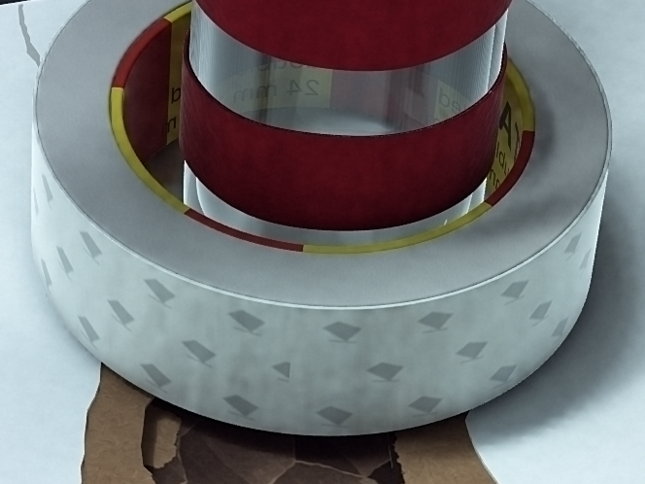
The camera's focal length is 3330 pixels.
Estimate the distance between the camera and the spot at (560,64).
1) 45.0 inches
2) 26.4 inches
2)
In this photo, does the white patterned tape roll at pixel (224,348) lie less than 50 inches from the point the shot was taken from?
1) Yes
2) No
1)
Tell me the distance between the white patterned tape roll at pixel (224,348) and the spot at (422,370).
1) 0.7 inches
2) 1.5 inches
2)
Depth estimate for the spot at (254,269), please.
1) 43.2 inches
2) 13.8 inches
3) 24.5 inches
3)
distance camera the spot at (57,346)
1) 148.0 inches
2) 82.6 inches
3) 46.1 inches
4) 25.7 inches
4)
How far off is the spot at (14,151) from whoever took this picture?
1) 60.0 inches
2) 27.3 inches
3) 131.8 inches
2)
